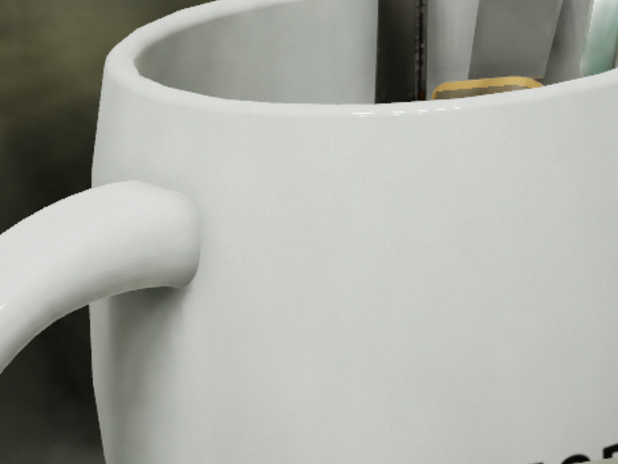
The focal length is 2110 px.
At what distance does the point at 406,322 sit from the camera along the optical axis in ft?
0.857

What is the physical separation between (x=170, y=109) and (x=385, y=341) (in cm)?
4.1

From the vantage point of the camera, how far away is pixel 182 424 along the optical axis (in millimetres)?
278

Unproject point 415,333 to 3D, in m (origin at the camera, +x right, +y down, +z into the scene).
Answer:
(0.013, 0.013, 0.261)

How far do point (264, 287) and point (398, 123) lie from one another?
27 mm

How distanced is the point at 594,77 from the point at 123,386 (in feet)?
0.252

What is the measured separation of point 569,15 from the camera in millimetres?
327

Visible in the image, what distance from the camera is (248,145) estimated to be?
0.264m

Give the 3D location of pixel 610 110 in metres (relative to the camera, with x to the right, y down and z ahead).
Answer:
(0.038, -0.015, 0.265)

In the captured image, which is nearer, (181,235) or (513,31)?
(181,235)

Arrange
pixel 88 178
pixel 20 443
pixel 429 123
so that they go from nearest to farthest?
1. pixel 429 123
2. pixel 20 443
3. pixel 88 178

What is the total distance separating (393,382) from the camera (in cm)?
26.3

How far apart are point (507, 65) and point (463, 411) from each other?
0.255 ft

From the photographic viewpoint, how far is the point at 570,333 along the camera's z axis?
0.264 m

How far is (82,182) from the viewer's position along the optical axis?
353 millimetres

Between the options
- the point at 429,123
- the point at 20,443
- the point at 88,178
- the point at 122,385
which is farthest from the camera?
the point at 88,178

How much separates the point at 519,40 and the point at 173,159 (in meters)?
0.074

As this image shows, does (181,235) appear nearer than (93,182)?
Yes

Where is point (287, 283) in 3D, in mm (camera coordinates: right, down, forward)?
(-3, 6, 264)

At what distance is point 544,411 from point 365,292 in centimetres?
2.8

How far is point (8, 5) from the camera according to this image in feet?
1.083

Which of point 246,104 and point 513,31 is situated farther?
point 513,31

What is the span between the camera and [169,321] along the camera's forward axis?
0.905ft
